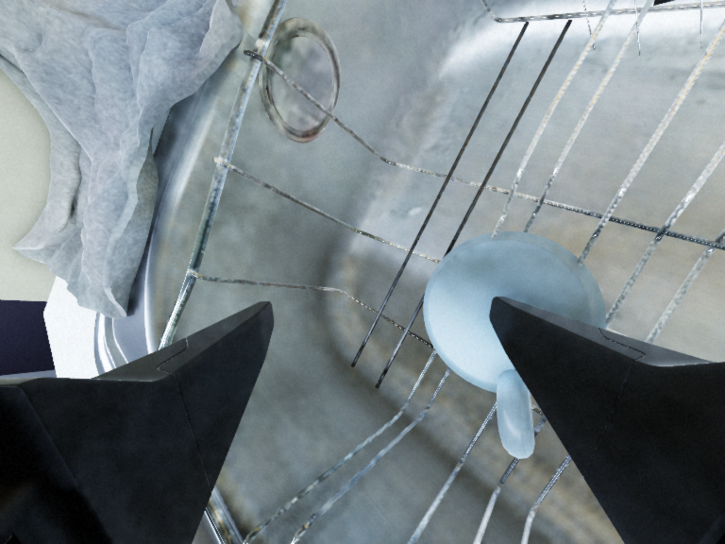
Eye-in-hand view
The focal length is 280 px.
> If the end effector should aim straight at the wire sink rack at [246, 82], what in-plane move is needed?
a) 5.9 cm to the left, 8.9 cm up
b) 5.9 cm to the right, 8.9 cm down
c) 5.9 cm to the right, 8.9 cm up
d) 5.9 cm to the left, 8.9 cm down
a) 5.9 cm to the left, 8.9 cm up
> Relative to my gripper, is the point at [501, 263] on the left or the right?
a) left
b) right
b) right
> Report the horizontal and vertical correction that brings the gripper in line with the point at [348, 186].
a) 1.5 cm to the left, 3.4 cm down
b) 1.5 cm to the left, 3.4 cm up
b) 1.5 cm to the left, 3.4 cm up
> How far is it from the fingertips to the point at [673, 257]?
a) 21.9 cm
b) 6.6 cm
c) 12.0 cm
a) 21.9 cm
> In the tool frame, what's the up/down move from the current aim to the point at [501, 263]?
1.0 cm up.
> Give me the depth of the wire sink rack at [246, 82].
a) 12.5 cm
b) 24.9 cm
a) 12.5 cm
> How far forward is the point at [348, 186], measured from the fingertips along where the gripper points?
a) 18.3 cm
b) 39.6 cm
a) 18.3 cm
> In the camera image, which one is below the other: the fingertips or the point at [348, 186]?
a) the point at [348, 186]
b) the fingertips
b) the fingertips
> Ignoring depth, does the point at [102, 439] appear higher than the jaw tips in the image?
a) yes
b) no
b) no
